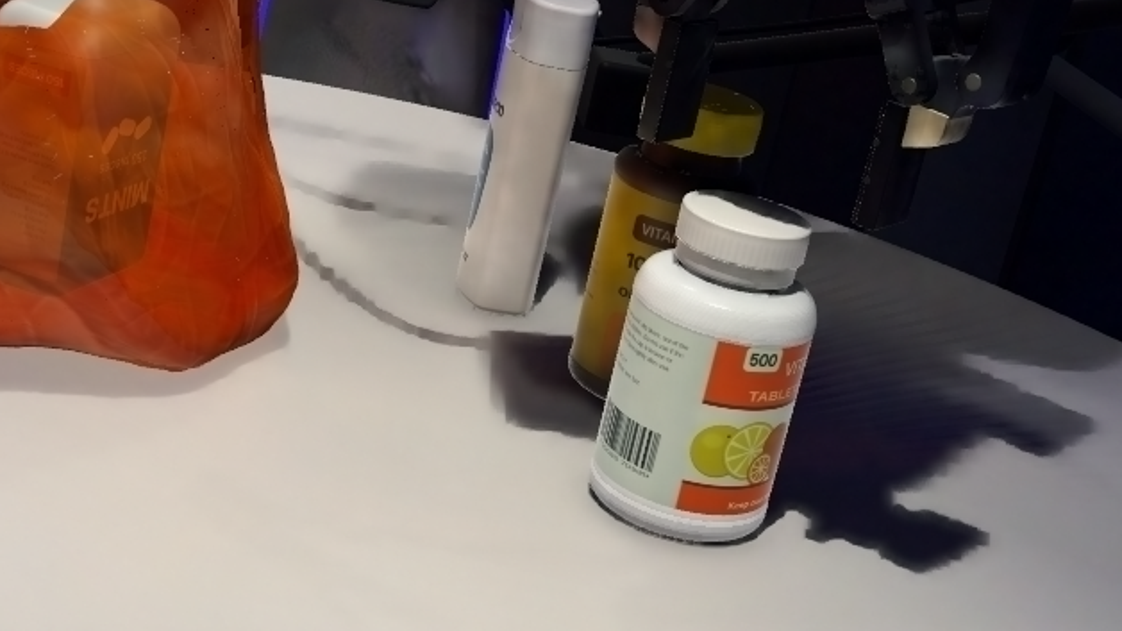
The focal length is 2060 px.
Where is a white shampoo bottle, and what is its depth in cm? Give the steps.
Location: (511, 270)
Edges: (489, 310), (544, 64)
Span in the image = √((544 - 489)² + (310 - 64)²) = 252 px
True span ≈ 9.5 cm
Depth = focal length × true span / span in the image = 2060 × 9.5 / 252 = 77.7 cm
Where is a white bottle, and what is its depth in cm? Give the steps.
Location: (678, 406)
Edges: (666, 535), (730, 284)
Span in the image = √((730 - 666)² + (535 - 284)²) = 259 px
True span ≈ 7.8 cm
Depth = focal length × true span / span in the image = 2060 × 7.8 / 259 = 62.0 cm
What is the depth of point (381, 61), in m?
1.19
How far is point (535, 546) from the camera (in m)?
0.59
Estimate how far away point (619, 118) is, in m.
1.56
